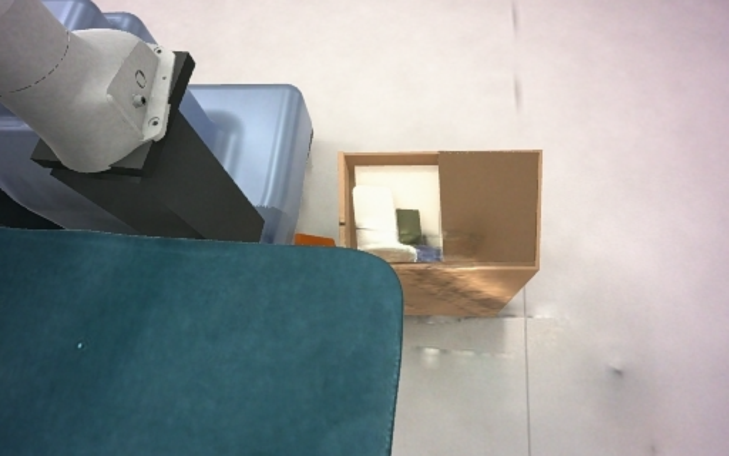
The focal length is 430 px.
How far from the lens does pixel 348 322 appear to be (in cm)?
48.0

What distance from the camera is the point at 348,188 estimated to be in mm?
955

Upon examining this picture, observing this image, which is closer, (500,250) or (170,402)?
(170,402)

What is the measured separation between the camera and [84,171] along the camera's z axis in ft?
1.879

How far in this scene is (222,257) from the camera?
0.526 metres

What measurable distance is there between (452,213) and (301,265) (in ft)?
1.386

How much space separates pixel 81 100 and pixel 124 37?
12.5cm

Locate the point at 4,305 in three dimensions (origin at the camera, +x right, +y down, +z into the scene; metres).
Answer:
(-0.447, 0.097, 0.529)

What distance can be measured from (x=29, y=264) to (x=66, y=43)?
282 millimetres

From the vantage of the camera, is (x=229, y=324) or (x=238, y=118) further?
(x=238, y=118)

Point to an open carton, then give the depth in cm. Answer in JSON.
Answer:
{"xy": [456, 267], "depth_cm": 80.0}

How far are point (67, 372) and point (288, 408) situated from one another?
10.40 inches

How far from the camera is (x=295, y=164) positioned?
1.181 metres

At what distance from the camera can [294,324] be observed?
1.591 ft

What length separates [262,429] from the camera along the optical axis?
17.52 inches

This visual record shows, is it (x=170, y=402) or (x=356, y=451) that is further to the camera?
(x=170, y=402)

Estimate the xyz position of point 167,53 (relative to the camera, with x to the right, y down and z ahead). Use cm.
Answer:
(-29.5, -26.1, 63.5)

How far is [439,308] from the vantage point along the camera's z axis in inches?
44.03
